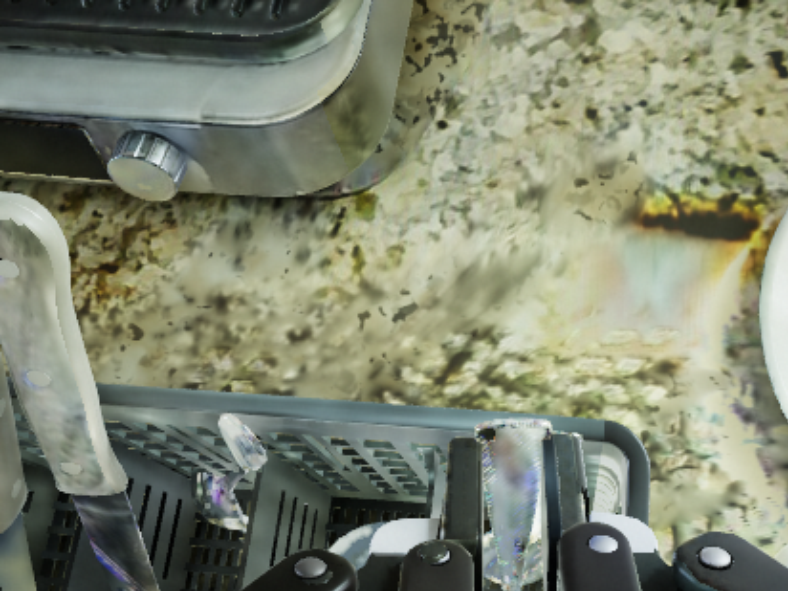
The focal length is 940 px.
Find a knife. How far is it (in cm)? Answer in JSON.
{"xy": [46, 331], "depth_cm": 23.1}
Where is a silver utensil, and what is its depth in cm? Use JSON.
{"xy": [203, 492], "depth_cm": 35.0}
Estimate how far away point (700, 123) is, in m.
0.44
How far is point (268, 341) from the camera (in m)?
0.42
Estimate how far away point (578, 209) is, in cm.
43.0
